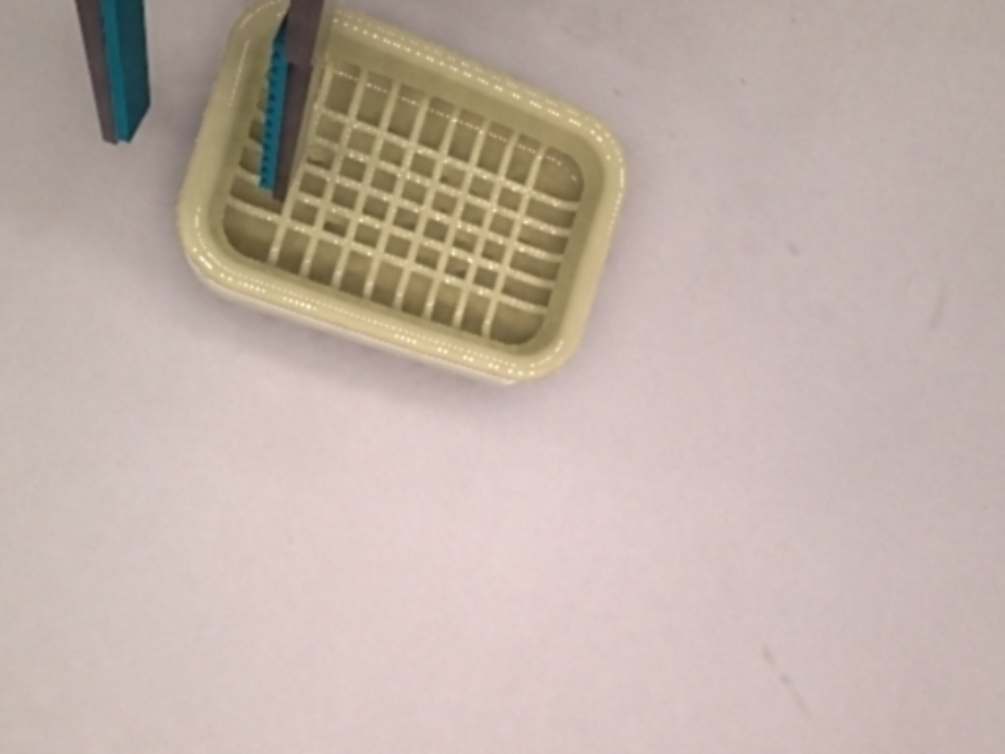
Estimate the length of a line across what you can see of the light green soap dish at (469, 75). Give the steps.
Actual size: about 12.1 cm
Edge pixels: (201, 126), (606, 255)
Size in the image = sqrt((606 - 201)^2 + (255 - 126)^2) = 425 px
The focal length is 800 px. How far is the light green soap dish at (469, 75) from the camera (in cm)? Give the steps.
Distance from the camera = focal length * actual size / size in the image = 800 * 12.1 / 425 = 22.8 cm
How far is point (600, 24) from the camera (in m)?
0.274
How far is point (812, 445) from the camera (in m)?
0.307
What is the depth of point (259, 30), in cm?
21.7
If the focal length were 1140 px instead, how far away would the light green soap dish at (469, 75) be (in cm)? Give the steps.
Distance from the camera = focal length * actual size / size in the image = 1140 * 12.1 / 425 = 32.5 cm
